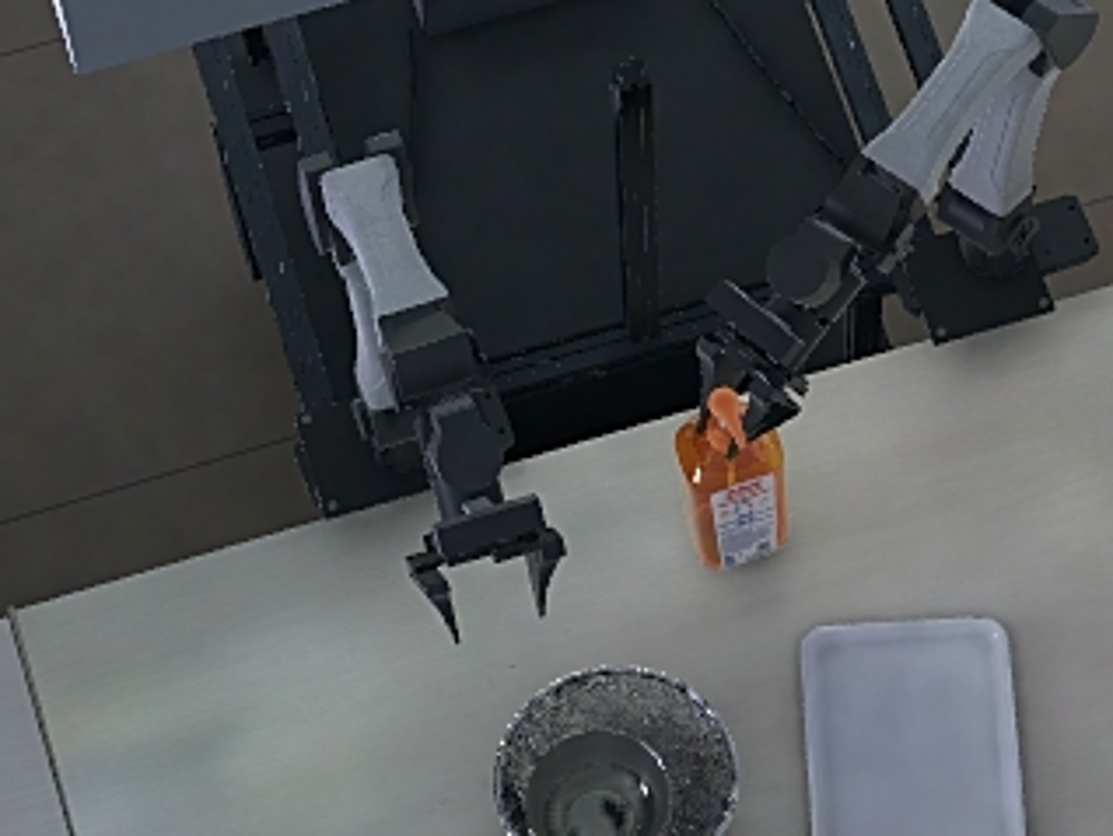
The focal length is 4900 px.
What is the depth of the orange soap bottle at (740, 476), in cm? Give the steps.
Physical size: about 9.4 cm
Opposite edges: (679, 484), (783, 471)
Size in the image = sqrt((783 - 679)^2 + (484 - 471)^2) = 105 px
Distance from the camera = focal length * physical size / size in the image = 4900 * 9.4 / 105 = 438.7 cm
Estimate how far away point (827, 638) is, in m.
4.540
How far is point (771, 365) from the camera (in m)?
4.315
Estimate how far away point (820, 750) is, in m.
4.484
